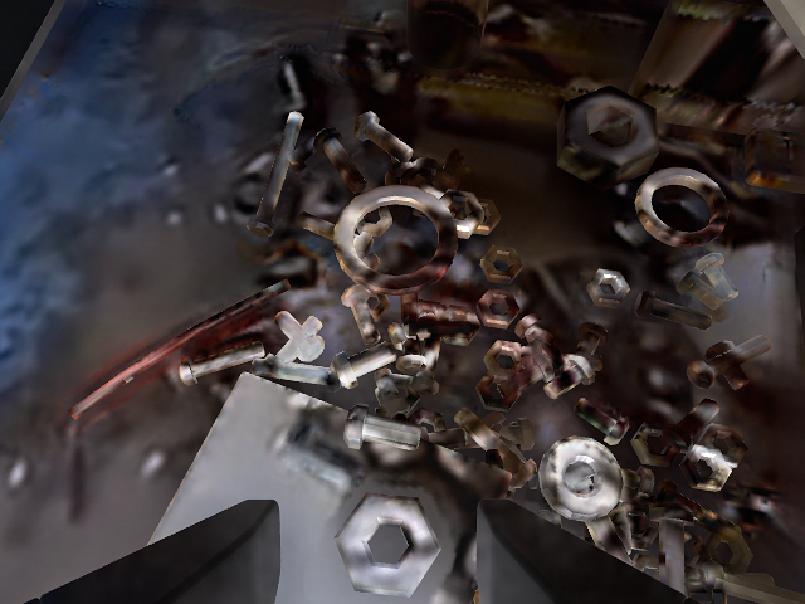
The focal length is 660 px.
Where along the depth axis is the big steel nut seen at <590, 107>, counting from the camera (inches)? Round it. Answer: 5in
Planning a pinch grasp: is the big steel nut seen at <590, 107> narrower than the 1.4in finger gap? Answer: Yes
